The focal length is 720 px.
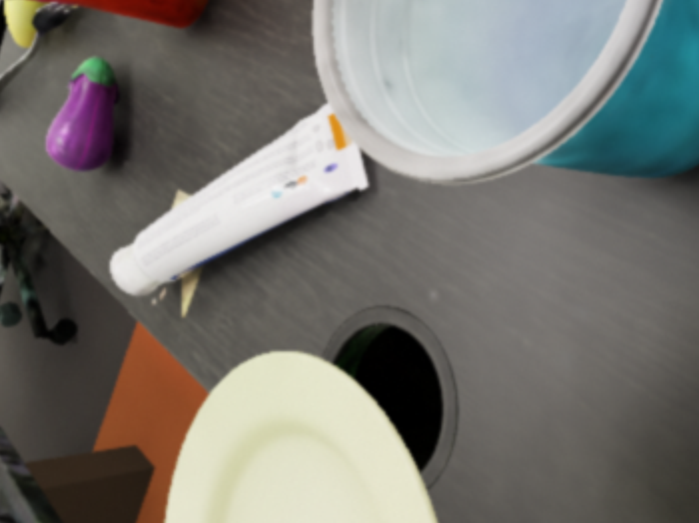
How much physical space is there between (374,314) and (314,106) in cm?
11.7

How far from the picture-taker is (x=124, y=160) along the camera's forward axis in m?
0.514

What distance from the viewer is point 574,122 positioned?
136mm

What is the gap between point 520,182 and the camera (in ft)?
0.939

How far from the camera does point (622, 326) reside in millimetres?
251

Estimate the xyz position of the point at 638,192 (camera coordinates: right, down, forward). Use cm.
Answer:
(10.7, -2.5, 24.8)

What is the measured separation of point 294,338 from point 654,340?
0.192 meters

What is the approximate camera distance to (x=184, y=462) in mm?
187

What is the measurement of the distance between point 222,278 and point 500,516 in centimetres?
21.2

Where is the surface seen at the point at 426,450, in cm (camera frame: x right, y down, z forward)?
(4.6, 10.5, 40.8)

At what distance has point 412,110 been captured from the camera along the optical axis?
7.75 inches

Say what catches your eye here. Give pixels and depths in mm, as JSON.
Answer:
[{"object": "white tube", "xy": [236, 208], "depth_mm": 380}, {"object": "teal tall cup", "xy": [548, 38], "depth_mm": 244}]

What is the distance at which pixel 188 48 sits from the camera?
1.541ft

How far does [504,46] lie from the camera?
23.4 centimetres
